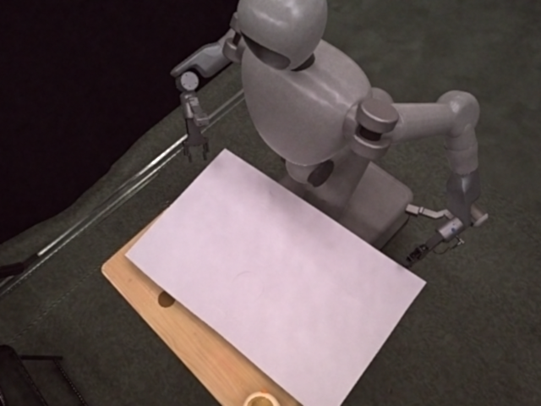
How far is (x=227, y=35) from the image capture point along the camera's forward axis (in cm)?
171.0

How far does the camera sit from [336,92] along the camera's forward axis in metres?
1.250

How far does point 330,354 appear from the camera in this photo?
1490 millimetres

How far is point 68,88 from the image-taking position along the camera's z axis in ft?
7.054

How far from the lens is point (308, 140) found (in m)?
1.338

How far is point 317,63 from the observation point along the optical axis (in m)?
1.276

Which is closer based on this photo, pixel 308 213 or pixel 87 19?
pixel 308 213

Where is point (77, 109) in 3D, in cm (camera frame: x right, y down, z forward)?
(-82.2, -39.8, 223.9)

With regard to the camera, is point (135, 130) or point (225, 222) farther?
point (135, 130)

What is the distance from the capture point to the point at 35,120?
6.729 feet

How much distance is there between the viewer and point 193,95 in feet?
5.803

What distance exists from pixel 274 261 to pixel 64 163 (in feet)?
3.835

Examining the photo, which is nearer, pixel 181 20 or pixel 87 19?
pixel 87 19

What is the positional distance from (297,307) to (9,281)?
1.505m

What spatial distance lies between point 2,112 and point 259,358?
1.329 metres

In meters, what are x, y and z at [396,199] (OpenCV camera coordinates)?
(0.500, -0.015, 2.094)

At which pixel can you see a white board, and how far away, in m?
[253,258], 1.636 m

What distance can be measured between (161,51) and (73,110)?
0.479 m
